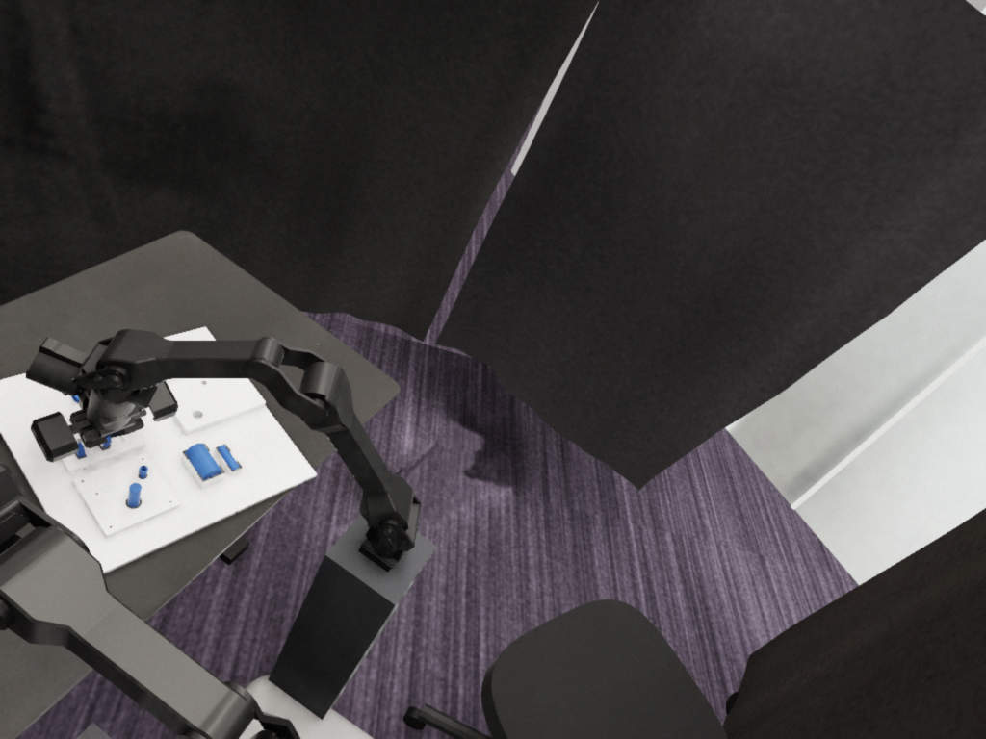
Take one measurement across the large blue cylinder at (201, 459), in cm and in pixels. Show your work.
Physical span ≈ 6.1 cm
Opposite edges: (192, 445), (212, 476)
Span in pixels = √((212 - 192)² + (476 - 445)²) = 37 px
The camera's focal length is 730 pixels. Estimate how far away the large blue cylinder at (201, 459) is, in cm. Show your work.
Depth = focal length × physical span / span in pixels = 730 × 6.1 / 37 = 120.4 cm
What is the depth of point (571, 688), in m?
1.483
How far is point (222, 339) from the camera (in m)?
1.404
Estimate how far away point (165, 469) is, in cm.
116.5
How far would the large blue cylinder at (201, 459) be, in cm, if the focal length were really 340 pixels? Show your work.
Depth = focal length × physical span / span in pixels = 340 × 6.1 / 37 = 56.1 cm
